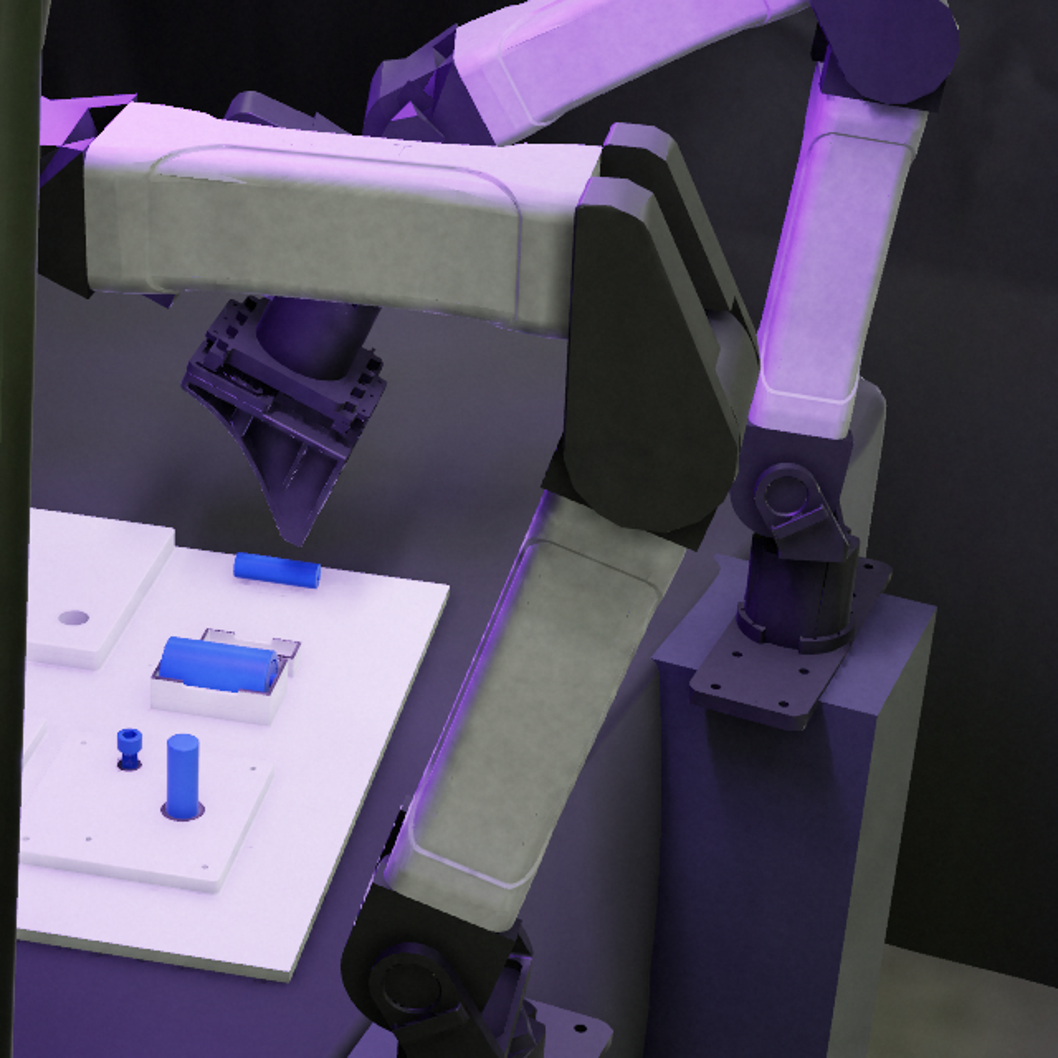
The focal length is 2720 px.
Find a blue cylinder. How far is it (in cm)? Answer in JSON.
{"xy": [248, 564], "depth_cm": 157.8}
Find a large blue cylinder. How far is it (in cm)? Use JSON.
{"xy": [235, 667], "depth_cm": 144.3}
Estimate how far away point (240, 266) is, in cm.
98.2
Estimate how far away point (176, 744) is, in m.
1.33
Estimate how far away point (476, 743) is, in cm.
105.7
